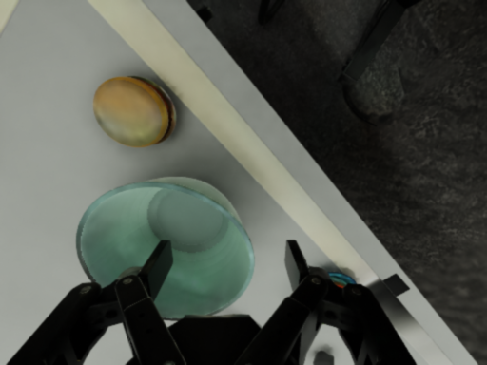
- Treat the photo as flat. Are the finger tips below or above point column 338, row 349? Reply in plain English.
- The finger tips appear above point column 338, row 349 in the photo.
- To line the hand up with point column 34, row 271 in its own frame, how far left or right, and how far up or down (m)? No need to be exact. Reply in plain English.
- Aligning the claw with point column 34, row 271 in the gripper's frame takes 0.29 m to the left and 0.12 m down.
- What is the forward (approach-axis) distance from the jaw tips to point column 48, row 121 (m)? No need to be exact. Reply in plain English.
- The remaining forward travel before the fingers are even with point column 48, row 121 is 0.08 m.
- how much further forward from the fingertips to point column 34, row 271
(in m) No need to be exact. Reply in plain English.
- The gripper's remaining advance to be level with point column 34, row 271 is 0.10 m.
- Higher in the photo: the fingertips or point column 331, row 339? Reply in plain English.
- In the photo, the fingertips appear higher than point column 331, row 339.
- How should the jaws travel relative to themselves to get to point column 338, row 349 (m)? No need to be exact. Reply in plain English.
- In the tool frame, point column 338, row 349 is offset from the fingertips by 0.19 m to the right, 0.31 m down and 0.13 m forward.
